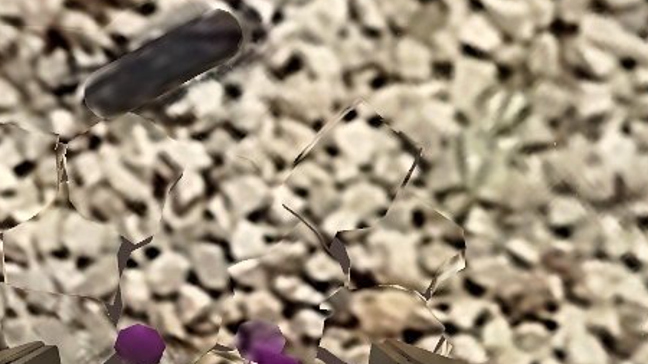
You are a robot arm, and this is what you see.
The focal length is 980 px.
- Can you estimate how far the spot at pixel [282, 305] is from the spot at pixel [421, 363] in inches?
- 1.2 in
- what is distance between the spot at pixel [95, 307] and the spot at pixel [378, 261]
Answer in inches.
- 1.3 in
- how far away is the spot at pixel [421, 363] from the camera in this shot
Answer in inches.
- 3.4 in
